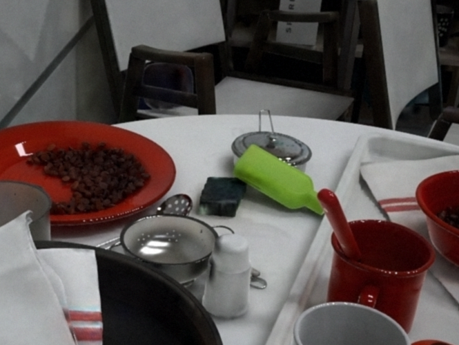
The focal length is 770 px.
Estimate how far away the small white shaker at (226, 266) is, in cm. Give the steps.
Actual size ≈ 7.8 cm
Opposite edges: (225, 317), (228, 233)
Size in pixels = sqrt((228 - 225)^2 + (317 - 233)^2) = 84 px
Depth = focal length * actual size / size in pixels = 770 * 7.8 / 84 = 71.5 cm
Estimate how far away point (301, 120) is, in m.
1.115
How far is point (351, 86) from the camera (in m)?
2.456
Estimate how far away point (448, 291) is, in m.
0.748
